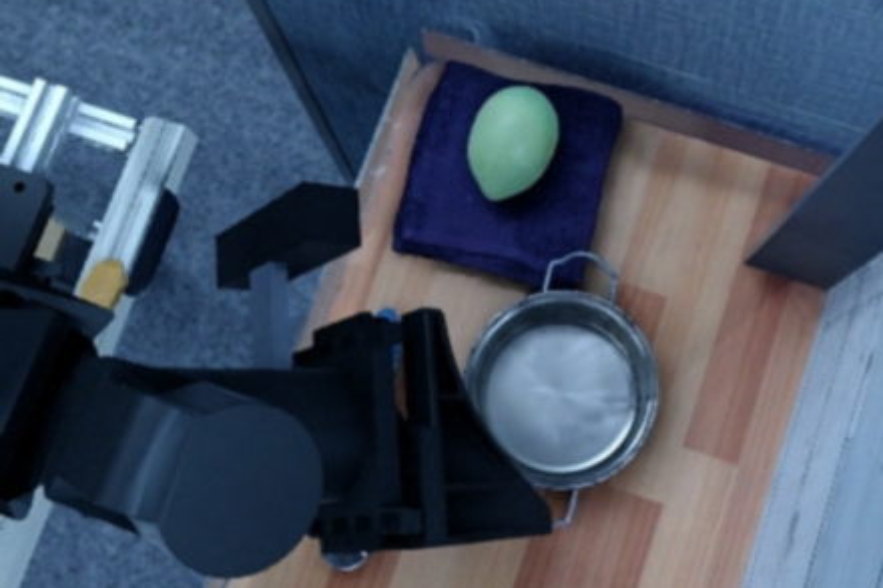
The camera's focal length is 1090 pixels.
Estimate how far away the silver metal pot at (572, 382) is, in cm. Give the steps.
True size ~ 9.8 cm
Opposite edges: (519, 301), (626, 463)
Size in the image = sqrt((626 - 519)**2 + (463 - 301)**2) = 194 px
Distance from the camera = focal length * true size / size in the image = 1090 * 9.8 / 194 = 55.1 cm
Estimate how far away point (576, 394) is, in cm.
57.4
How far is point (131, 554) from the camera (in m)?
1.15
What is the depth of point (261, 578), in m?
0.56
